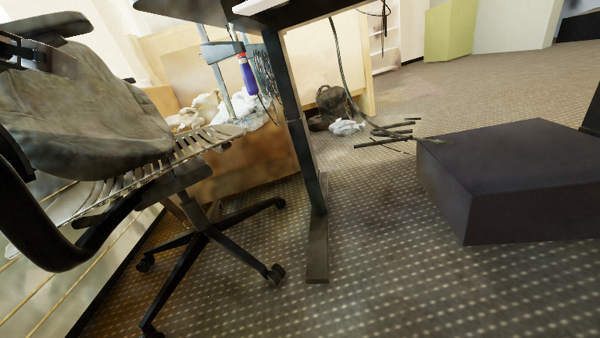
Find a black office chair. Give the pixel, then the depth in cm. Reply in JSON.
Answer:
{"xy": [52, 248], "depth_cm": 32.0}

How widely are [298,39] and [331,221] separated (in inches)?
51.24

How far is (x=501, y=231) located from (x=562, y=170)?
0.617ft

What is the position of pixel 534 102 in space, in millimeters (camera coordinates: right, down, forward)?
(1356, -386, 1155)

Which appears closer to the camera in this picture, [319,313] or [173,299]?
[319,313]

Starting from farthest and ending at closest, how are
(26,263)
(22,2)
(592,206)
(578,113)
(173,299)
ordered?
1. (578,113)
2. (22,2)
3. (173,299)
4. (26,263)
5. (592,206)

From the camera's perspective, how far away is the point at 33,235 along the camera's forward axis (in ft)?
0.99

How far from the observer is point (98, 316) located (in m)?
0.67

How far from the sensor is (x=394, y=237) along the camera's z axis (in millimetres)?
634

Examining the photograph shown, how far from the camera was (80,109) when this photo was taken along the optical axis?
512mm

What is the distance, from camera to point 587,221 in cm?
46.3

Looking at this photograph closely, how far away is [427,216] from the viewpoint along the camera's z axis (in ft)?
2.20

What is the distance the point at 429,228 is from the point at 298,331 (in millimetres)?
484

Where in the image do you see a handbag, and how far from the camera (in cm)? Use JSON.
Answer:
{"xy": [333, 107], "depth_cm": 156.3}

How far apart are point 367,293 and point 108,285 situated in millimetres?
931

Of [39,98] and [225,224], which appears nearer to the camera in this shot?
[39,98]

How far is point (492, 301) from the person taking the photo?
44.7 centimetres

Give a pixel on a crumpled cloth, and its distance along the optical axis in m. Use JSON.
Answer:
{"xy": [351, 126], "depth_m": 1.463}

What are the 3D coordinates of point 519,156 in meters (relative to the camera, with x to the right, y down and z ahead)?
(0.591, -0.033, 0.537)

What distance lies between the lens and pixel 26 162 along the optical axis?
1.014 feet
